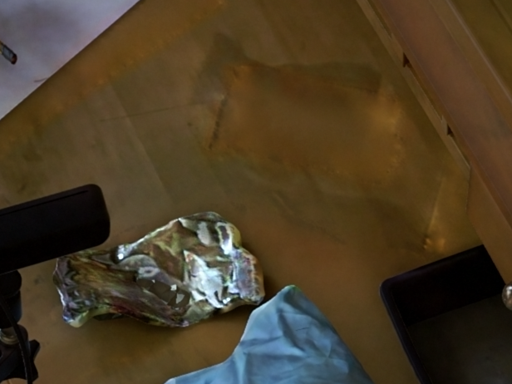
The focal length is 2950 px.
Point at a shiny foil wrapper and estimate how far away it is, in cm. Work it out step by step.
Position in the image: (200, 251)
Opposite edges: (63, 307), (249, 252)
Size in the image = sqrt((249 - 63)**2 + (307 - 252)**2) = 194 px
Actual size ~ 15.3 cm
Distance = focal length * actual size / size in the image = 2950 * 15.3 / 194 = 232.7 cm
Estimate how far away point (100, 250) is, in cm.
233.8
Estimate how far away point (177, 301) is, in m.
2.314
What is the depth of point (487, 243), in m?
2.134
